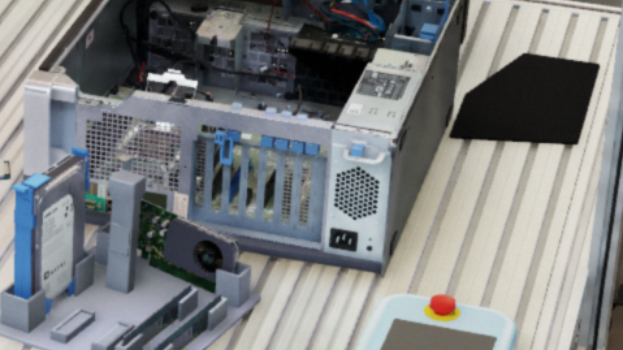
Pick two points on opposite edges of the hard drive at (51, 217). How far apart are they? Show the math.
Actual span ≈ 14.7 cm
Endpoints: (50, 166), (53, 299)
Apparent span = √((53 − 50)² + (299 − 166)²) = 133 px
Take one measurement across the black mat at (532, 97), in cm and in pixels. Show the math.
Actual span ≈ 15.7 cm
Endpoints: (465, 94), (590, 101)
Apparent span = √((590 − 465)² + (101 − 94)²) = 125 px
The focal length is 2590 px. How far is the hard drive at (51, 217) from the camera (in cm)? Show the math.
Depth = focal length × actual span ÷ apparent span = 2590 × 14.7 ÷ 133 = 286.3 cm
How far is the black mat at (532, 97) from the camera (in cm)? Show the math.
Depth = focal length × actual span ÷ apparent span = 2590 × 15.7 ÷ 125 = 325.3 cm
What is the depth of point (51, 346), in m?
2.67
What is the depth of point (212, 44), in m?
3.19
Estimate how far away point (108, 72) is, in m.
3.14
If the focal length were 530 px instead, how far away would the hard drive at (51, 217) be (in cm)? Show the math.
Depth = focal length × actual span ÷ apparent span = 530 × 14.7 ÷ 133 = 58.6 cm
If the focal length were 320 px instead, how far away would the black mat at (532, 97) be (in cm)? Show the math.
Depth = focal length × actual span ÷ apparent span = 320 × 15.7 ÷ 125 = 40.2 cm
